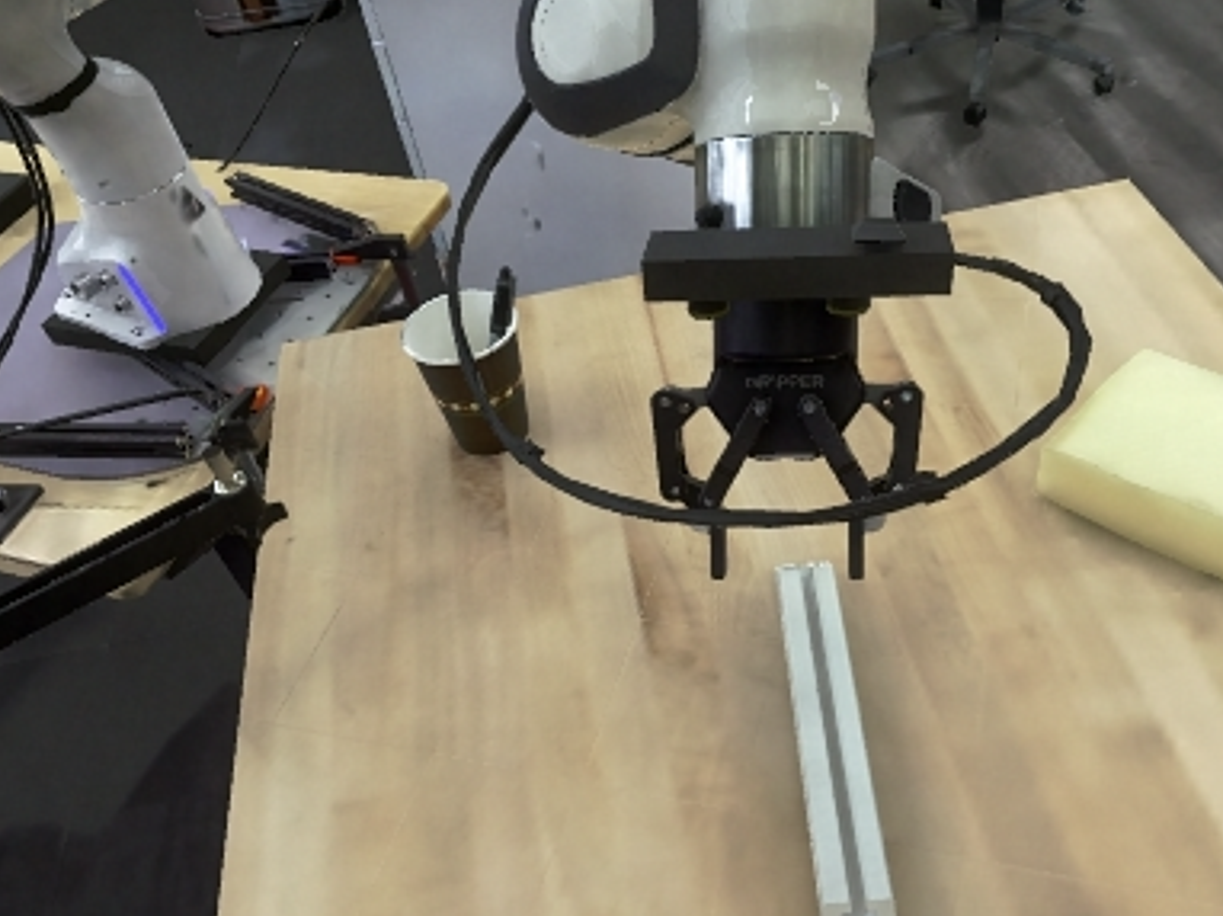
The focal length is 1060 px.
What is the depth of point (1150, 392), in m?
0.744
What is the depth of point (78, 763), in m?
1.787
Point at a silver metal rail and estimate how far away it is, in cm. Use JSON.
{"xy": [830, 799], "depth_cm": 58.8}
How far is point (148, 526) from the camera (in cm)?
64.5
